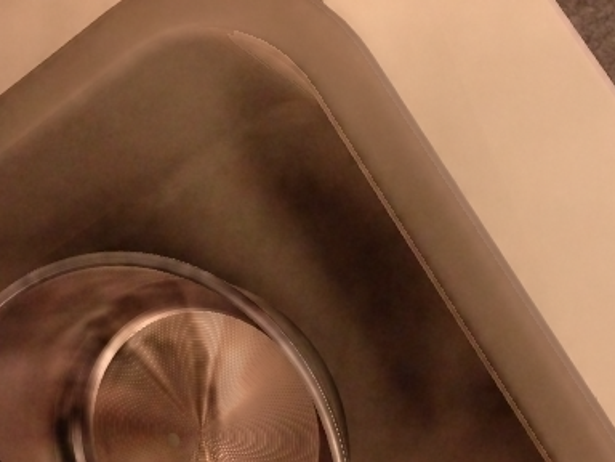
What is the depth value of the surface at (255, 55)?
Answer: Roughly 16 centimeters.
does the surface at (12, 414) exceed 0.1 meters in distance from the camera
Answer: Yes
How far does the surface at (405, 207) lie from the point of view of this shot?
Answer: Around 14 centimeters.
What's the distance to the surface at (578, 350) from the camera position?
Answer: Roughly 13 centimeters from the viewpoint.
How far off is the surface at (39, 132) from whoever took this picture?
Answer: Its depth is about 16 centimeters.
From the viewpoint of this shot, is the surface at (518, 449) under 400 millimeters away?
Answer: Yes
